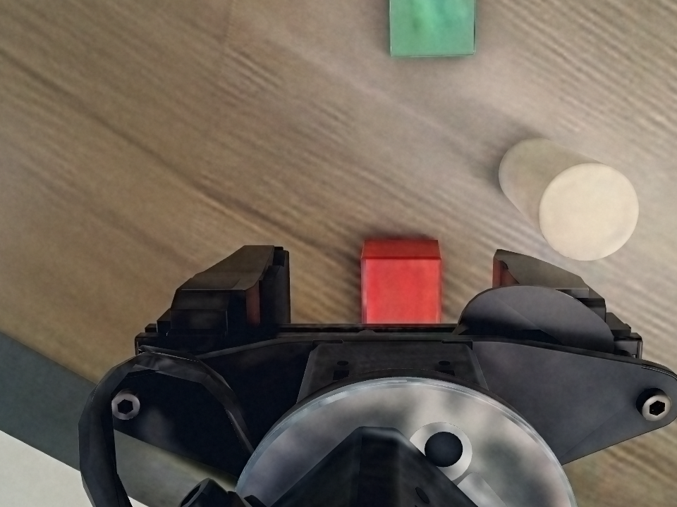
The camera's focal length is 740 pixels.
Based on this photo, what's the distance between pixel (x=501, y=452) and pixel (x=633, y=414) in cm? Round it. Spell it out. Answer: Six centimetres
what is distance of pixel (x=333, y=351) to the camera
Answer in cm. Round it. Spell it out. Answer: Twelve centimetres
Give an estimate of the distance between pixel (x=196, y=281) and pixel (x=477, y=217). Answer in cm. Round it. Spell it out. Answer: Eighteen centimetres
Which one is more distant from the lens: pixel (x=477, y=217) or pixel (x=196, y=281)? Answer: Pixel (x=477, y=217)
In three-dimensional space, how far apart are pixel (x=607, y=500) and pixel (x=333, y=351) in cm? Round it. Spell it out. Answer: Twenty-six centimetres
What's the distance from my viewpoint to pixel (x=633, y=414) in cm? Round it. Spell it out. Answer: Twelve centimetres
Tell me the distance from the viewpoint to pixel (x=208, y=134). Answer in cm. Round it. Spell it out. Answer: Thirty centimetres
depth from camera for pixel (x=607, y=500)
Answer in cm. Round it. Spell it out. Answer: Thirty-three centimetres
